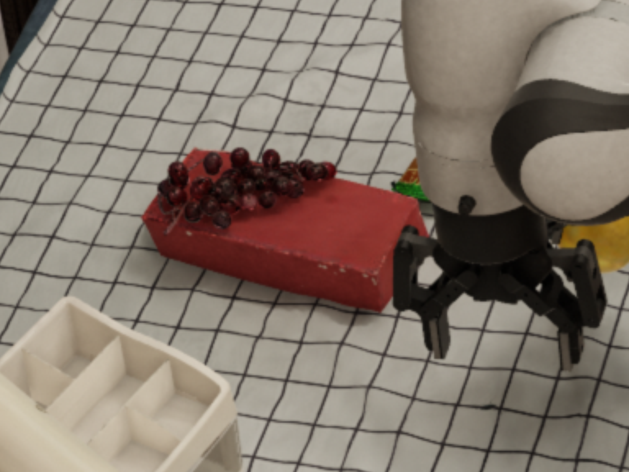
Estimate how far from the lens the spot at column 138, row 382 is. 2.17 m.
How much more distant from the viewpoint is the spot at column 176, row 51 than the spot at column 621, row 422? 0.46 m.
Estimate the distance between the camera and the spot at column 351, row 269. 2.47 m.
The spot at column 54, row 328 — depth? 2.16 m.
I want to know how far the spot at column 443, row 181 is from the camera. 1.87 m.
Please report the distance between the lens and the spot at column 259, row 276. 2.53 m.
